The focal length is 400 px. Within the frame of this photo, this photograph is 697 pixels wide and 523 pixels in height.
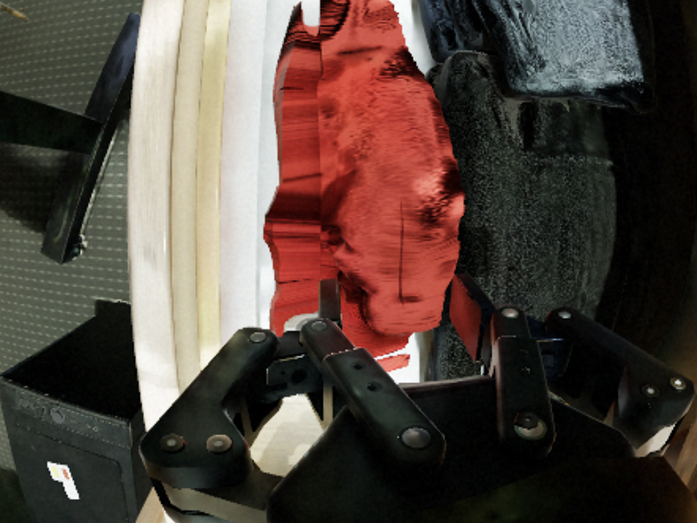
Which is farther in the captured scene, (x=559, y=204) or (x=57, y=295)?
(x=57, y=295)

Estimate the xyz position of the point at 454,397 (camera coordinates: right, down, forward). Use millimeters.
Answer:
(26, 34, 93)

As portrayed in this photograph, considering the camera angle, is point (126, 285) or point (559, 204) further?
point (126, 285)

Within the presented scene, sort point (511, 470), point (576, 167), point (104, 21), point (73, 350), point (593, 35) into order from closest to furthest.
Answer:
point (511, 470), point (593, 35), point (576, 167), point (73, 350), point (104, 21)

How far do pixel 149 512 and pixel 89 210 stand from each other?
2.546ft

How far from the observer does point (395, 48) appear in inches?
9.75

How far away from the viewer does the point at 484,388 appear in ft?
0.311

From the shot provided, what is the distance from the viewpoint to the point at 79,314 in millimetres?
860

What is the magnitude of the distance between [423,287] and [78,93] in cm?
97.0

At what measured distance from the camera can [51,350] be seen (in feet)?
1.811

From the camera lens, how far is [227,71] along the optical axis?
0.175 meters

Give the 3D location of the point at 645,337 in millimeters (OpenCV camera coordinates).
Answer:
(304, 85, 331)

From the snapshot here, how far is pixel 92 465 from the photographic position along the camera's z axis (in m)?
0.451

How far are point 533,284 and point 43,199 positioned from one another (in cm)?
105.8

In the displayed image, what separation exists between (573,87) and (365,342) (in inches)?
8.54

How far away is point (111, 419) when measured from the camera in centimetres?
44.4

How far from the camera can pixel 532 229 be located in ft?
0.838
